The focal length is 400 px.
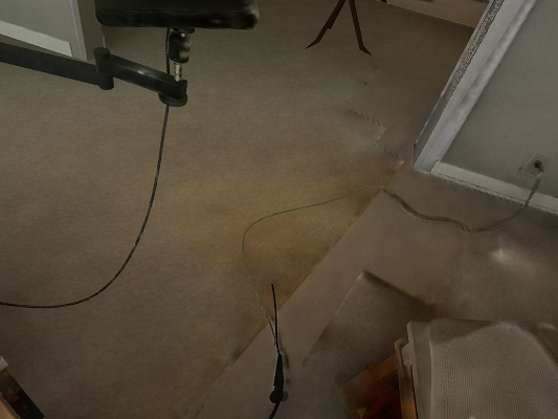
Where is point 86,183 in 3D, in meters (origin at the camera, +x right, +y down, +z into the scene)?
(-0.836, -0.111, 1.681)

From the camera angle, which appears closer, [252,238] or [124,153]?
[252,238]

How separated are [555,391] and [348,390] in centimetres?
53.1

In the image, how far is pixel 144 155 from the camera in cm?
187.4

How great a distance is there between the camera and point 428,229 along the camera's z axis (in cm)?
187.4

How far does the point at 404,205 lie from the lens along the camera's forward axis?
196.3 cm

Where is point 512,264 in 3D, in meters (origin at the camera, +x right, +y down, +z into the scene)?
(1.045, 0.246, 1.817)

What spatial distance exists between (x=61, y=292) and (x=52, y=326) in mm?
123

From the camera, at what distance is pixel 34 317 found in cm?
124.4

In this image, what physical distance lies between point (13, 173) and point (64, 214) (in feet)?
1.122

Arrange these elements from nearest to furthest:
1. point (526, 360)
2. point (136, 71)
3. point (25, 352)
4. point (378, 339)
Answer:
point (136, 71)
point (526, 360)
point (25, 352)
point (378, 339)

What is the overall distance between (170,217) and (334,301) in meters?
0.748

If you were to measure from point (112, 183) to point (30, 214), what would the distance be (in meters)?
0.338

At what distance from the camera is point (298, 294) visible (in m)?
1.494

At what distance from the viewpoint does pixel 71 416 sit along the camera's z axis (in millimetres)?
1078

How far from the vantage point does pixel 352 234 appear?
5.790 ft

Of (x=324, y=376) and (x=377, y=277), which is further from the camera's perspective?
(x=377, y=277)

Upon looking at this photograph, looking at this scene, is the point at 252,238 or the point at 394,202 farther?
the point at 394,202

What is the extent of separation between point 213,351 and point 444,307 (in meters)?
0.917

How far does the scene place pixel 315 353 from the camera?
1.345m

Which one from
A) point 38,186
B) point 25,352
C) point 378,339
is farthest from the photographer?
point 38,186

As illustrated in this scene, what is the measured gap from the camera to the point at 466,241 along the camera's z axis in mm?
1867

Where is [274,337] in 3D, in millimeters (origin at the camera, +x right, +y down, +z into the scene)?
(-15, 434, 1338)
